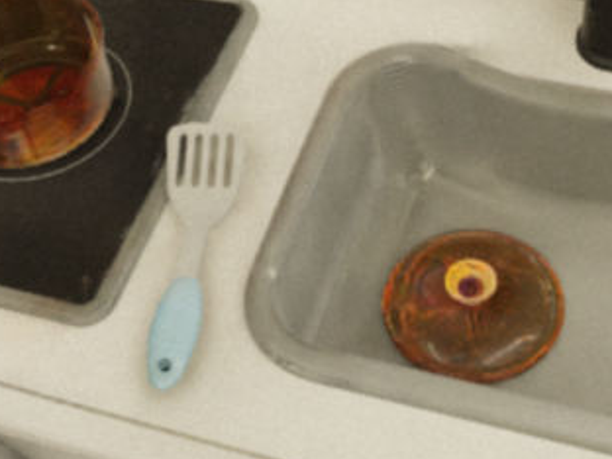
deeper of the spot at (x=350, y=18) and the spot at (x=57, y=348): spot at (x=350, y=18)
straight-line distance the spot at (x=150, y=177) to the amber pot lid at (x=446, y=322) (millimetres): 147
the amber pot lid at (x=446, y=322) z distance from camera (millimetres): 552
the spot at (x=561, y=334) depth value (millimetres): 553
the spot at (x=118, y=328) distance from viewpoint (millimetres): 505
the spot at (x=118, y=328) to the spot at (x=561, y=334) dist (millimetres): 197
